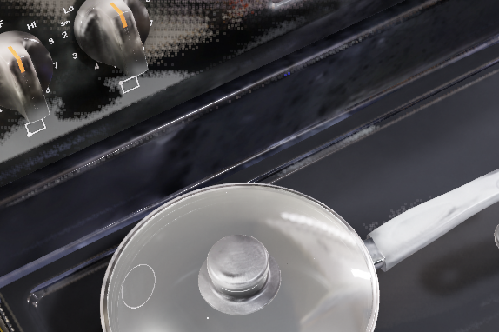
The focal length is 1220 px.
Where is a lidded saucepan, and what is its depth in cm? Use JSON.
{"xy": [201, 312], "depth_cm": 82.8}
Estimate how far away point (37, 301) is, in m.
0.964
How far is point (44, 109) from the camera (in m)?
0.804
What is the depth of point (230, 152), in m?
1.015
